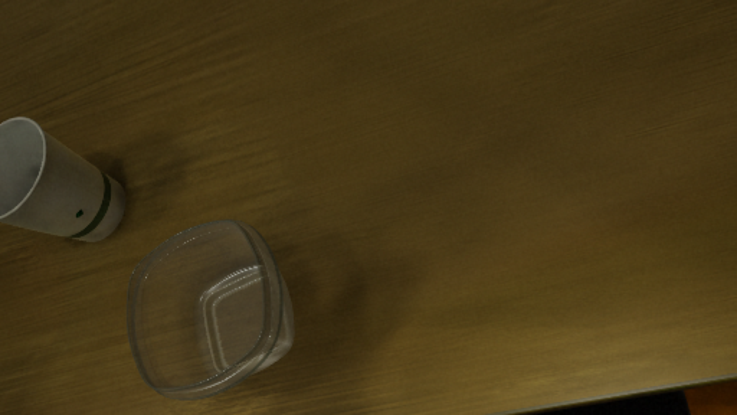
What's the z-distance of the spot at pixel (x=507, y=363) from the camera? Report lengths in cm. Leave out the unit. 46.7
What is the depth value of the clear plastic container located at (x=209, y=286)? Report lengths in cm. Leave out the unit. 56.8
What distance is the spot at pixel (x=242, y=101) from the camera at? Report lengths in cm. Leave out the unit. 63.4
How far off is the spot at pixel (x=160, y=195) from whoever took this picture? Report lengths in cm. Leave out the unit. 63.6
